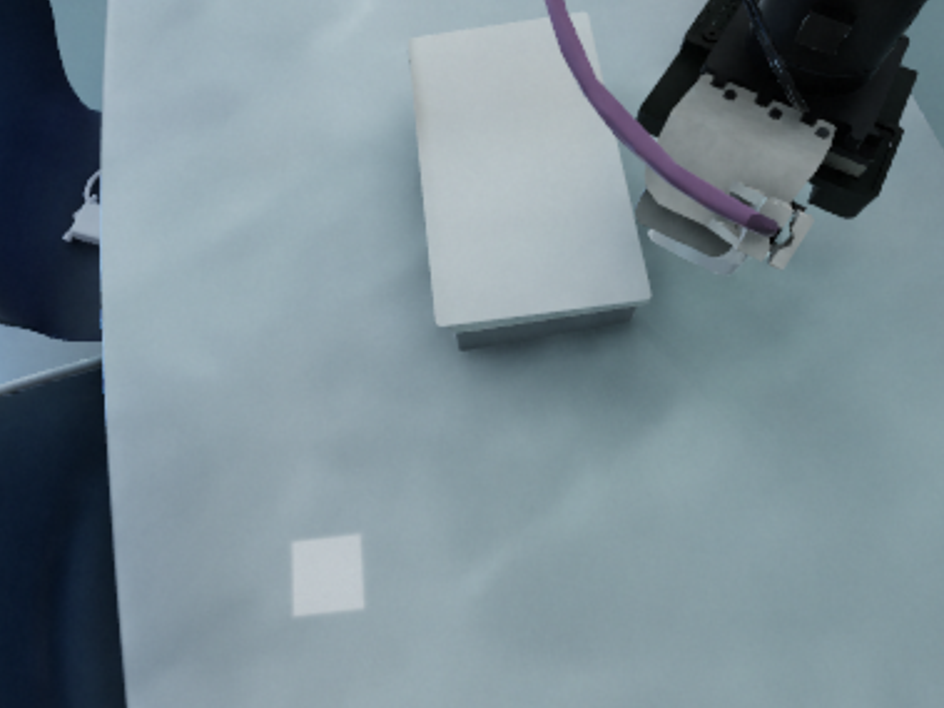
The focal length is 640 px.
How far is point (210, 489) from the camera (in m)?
0.475
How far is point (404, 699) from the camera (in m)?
0.417
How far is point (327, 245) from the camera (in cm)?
53.6
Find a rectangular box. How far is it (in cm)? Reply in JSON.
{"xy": [564, 188], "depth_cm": 45.0}
